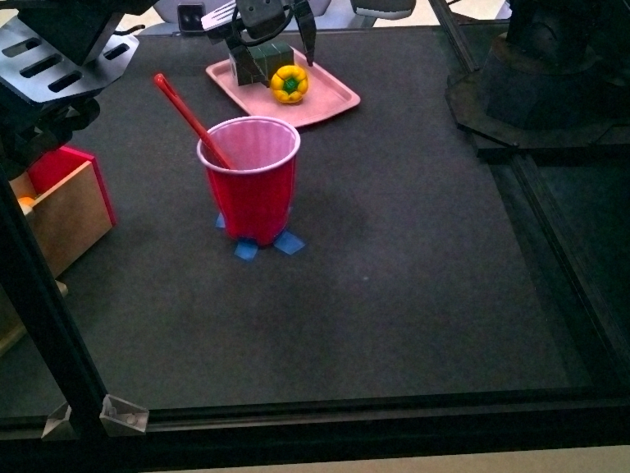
Need depth of the spot at (134, 296) from the camera. Use millimetres.
580
What's the camera depth reading for the yellow toy bell pepper at (298, 75)? Use millimetres.
810
Quick one: the orange-red utensil at (175, 99) nearer the lens than the dark green block at (281, 48)?
yep
